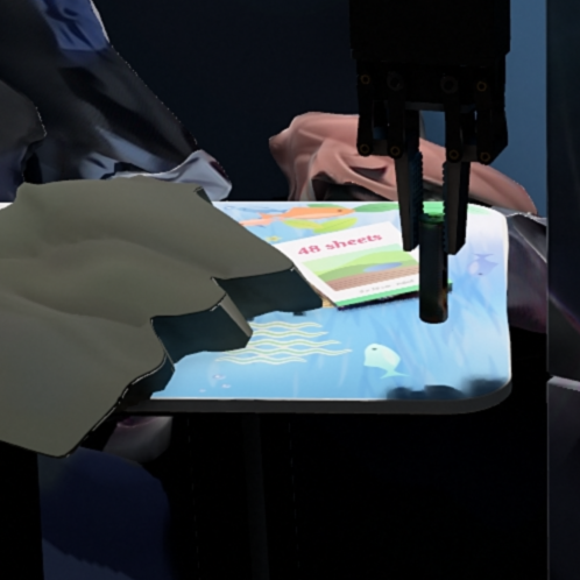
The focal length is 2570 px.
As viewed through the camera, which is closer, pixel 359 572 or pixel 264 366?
pixel 264 366

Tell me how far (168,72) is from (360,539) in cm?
72.1

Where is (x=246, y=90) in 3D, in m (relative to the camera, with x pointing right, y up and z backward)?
(-0.047, 0.217, -2.789)

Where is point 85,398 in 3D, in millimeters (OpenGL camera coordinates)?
(-131, -70, -1645)

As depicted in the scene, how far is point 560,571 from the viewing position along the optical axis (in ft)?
6.50

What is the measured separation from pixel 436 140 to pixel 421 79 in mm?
1426

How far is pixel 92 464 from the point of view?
2294 mm

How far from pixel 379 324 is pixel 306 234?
0.660 feet

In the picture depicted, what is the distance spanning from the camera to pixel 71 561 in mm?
2282

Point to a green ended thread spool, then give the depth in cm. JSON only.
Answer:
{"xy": [438, 276], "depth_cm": 164.2}

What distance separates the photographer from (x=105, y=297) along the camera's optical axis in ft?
5.62

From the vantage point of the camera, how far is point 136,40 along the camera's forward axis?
281.9 cm

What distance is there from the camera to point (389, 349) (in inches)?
68.39

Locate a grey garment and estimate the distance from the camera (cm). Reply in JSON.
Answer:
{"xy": [32, 361], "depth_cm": 166.4}

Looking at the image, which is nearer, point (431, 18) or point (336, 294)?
point (431, 18)

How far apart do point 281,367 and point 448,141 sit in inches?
8.34

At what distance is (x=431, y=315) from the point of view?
5.417 feet

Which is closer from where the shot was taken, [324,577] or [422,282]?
[422,282]

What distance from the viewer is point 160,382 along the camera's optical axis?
5.507 feet
